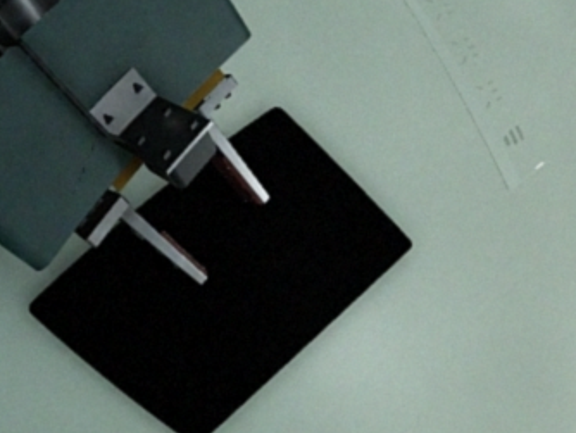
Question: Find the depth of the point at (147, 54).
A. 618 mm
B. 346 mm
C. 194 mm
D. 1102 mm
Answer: C. 194 mm

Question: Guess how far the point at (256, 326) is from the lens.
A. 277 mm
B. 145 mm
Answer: A. 277 mm

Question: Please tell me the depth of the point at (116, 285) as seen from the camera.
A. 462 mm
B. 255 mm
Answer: B. 255 mm

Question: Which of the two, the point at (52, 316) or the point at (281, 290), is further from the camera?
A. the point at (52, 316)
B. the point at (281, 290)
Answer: B. the point at (281, 290)

